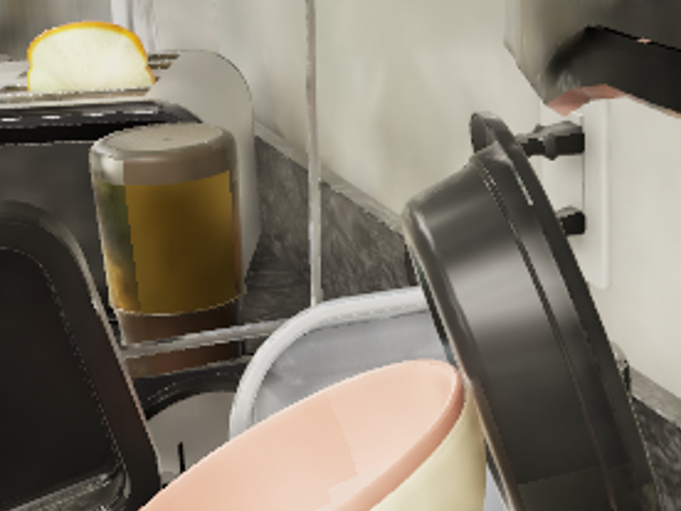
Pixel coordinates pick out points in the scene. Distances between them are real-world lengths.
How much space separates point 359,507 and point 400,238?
0.623 metres

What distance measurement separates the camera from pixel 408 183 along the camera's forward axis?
43.10 inches

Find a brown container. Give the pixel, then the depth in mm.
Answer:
(191, 262), 930 mm

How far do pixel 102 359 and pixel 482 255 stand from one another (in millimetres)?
182

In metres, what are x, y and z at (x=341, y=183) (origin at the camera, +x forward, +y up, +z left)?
(1.221, 0.057, -0.001)

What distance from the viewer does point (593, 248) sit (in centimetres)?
82.2

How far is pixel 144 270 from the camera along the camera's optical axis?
3.053 ft

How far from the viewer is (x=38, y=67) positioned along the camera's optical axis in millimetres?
1239

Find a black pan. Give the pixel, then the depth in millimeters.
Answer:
[558,366], 493 millimeters

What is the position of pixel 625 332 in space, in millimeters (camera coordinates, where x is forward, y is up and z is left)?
(814, -40, -149)

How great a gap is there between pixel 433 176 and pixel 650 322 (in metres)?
0.290

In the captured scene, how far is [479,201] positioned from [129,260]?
1.460 ft

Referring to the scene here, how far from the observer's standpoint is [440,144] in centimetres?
102.5

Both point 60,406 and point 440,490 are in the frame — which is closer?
point 440,490

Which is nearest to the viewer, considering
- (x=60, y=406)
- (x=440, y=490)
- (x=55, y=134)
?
(x=440, y=490)

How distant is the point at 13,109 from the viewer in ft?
3.859

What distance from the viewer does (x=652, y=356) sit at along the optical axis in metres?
0.789

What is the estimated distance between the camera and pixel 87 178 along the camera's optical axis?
1176 mm
